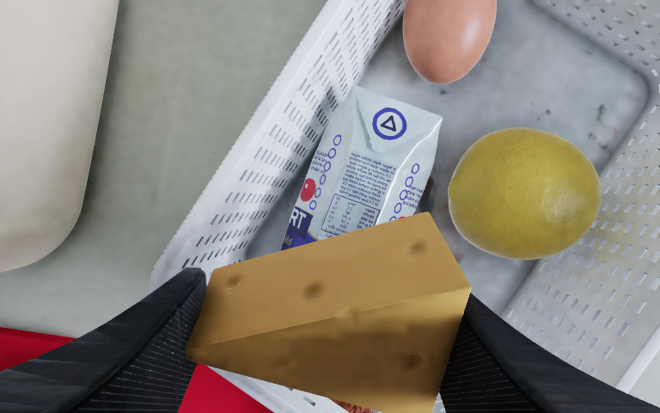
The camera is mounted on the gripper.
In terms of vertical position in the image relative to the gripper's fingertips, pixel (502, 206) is further up.
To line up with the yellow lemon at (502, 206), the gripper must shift right.
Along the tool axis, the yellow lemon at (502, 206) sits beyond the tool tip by 5.0 cm.
